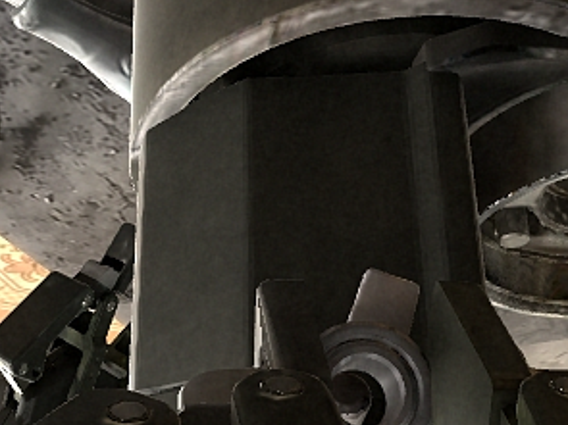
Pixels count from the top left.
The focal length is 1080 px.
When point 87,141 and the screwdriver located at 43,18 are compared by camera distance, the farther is point 87,141.
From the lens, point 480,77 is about 24.1 cm away.
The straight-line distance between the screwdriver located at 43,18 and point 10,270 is 29.0 cm.
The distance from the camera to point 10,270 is 68.2 cm.
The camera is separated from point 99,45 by 44.1 cm.
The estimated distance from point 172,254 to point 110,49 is 22.4 cm.
